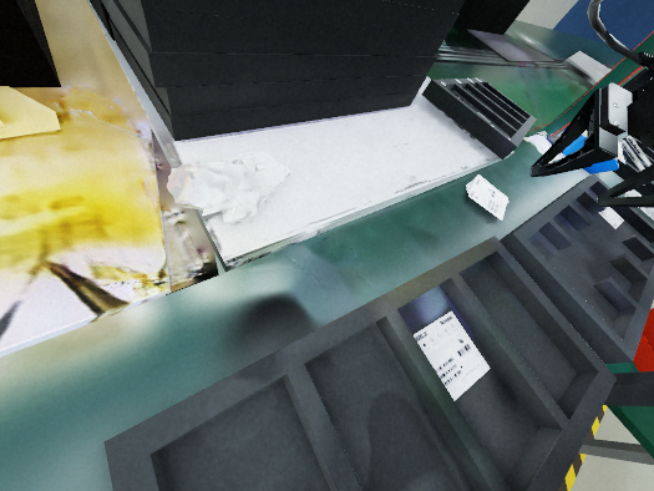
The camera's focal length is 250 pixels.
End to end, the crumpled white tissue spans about 4.9 in.
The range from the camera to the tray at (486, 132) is 19.8 in.
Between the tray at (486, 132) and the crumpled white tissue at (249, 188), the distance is 19.7 in.
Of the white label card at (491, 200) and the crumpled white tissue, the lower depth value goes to the crumpled white tissue.
